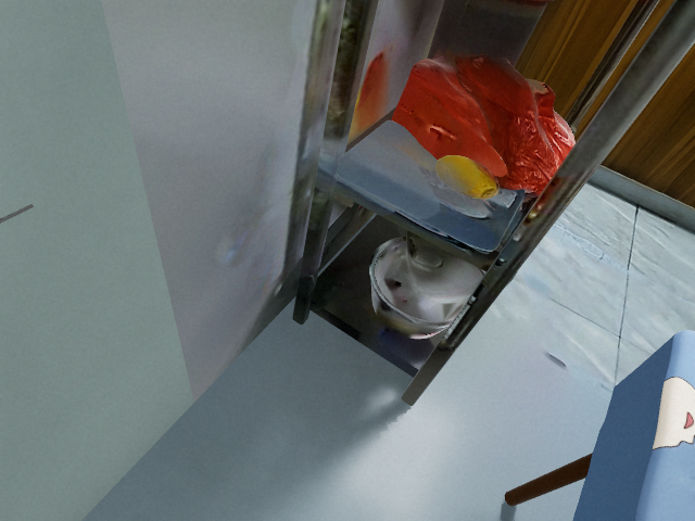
pixel <414, 212> distance from viewpoint (cm):
62
range pixel <496, 233> to pixel <456, 230> (cm):
6
pixel <433, 181> depth estimate (cm):
63
